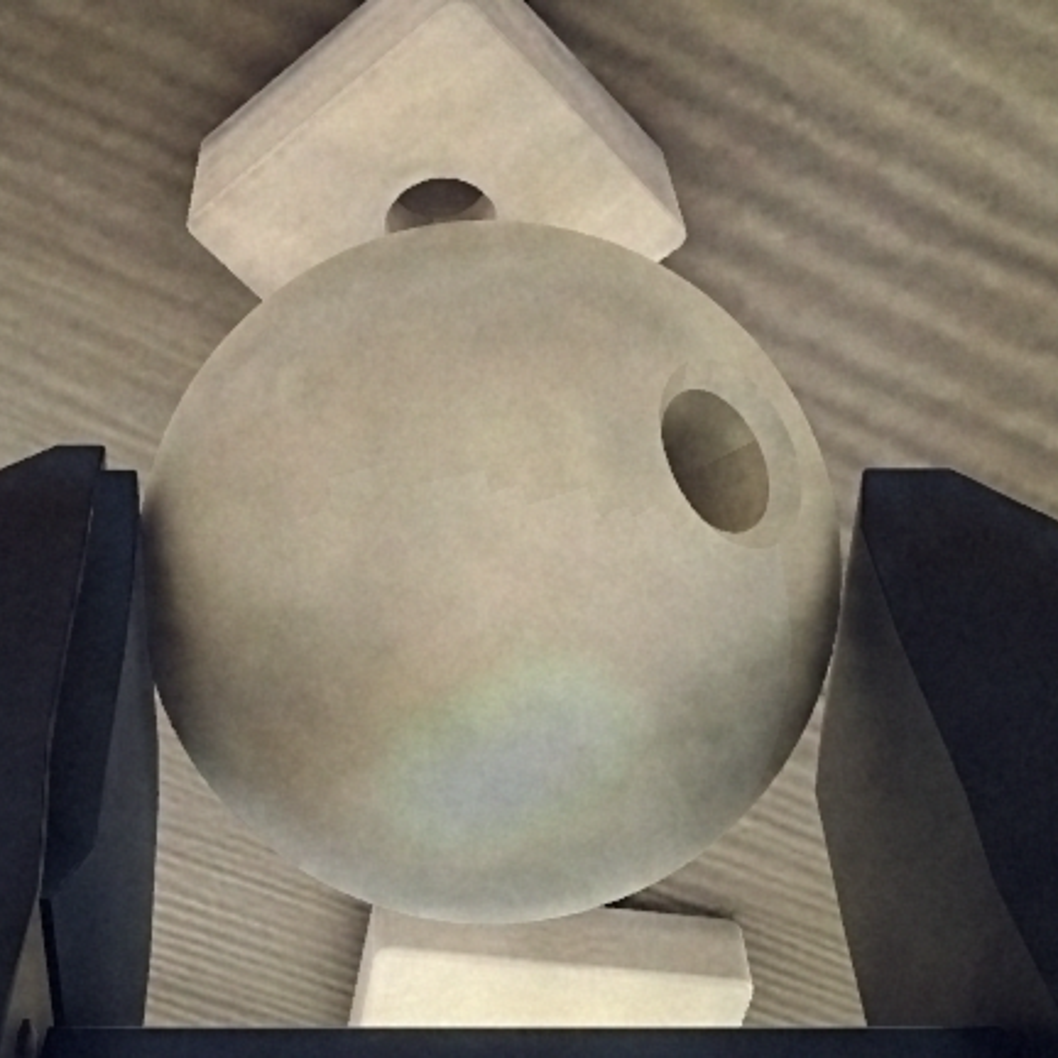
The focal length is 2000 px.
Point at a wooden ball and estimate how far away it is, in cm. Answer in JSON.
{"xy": [574, 669], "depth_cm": 10.3}
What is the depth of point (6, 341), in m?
0.191
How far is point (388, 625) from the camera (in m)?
0.103
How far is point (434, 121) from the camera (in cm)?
15.9
